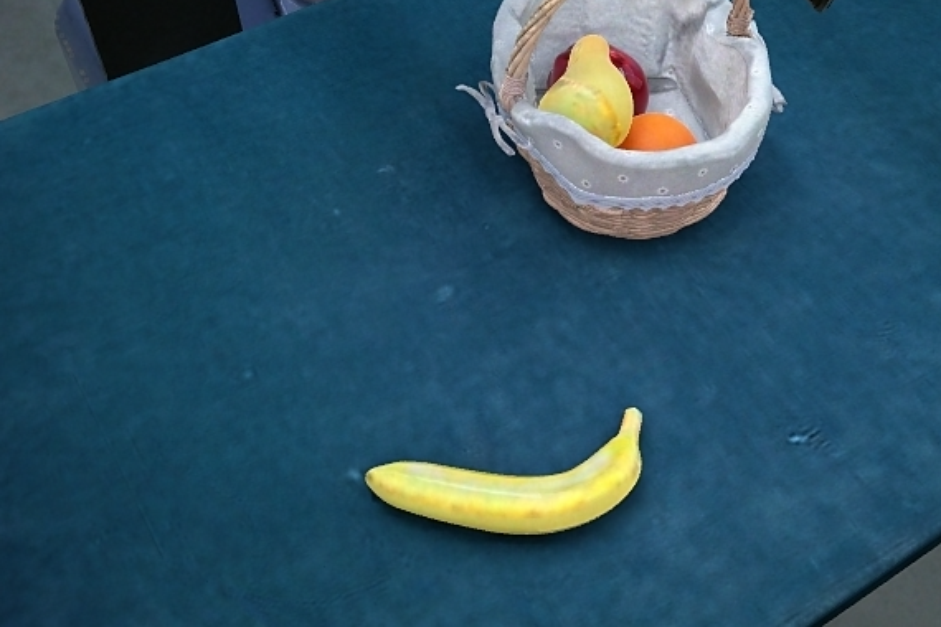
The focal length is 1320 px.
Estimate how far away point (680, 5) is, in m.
1.076
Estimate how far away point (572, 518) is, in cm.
87.7
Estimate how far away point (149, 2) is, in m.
1.285
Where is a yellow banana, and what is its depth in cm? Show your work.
Location: (435, 490)
Endpoints: (411, 511), (640, 459)
Size in pixels = √((640 - 411)² + (511 - 459)²) = 235 px
Actual size ≈ 15.7 cm
Distance from the camera = focal length · actual size / size in pixels = 1320 · 15.7 / 235 = 88.2 cm
